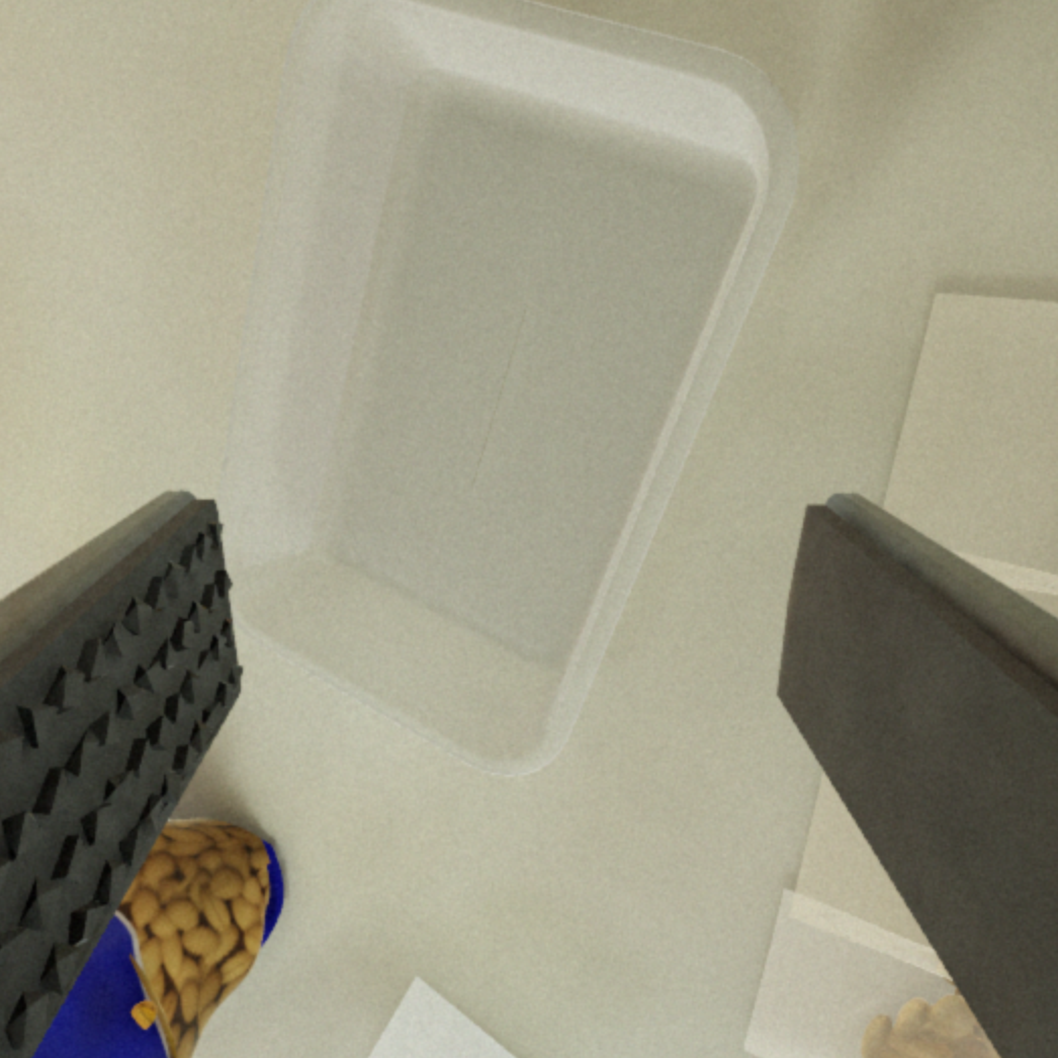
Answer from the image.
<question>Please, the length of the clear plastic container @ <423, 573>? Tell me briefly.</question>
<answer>Approximately 169 mm.</answer>
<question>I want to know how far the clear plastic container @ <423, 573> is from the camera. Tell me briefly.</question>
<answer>About 245 mm from the camera.</answer>
